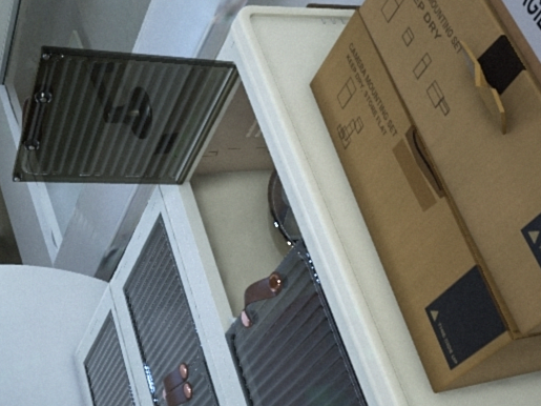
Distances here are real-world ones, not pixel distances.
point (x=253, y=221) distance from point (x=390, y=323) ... 38.6 cm
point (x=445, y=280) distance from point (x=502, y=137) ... 11.6 cm
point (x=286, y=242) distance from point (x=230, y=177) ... 14.6 cm
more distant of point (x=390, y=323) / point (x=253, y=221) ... point (x=253, y=221)
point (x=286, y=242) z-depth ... 92.9 cm
